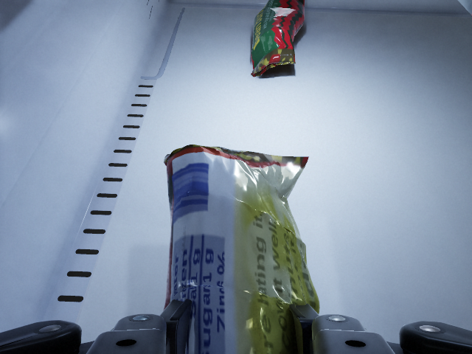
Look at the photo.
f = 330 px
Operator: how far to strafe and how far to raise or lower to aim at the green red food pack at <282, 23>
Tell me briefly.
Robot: About 50 millimetres right and 251 millimetres up.
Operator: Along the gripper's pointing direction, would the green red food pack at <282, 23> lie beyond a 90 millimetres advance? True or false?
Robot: true
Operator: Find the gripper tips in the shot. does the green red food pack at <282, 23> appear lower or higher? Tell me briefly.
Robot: The green red food pack at <282, 23> is higher in the shot.
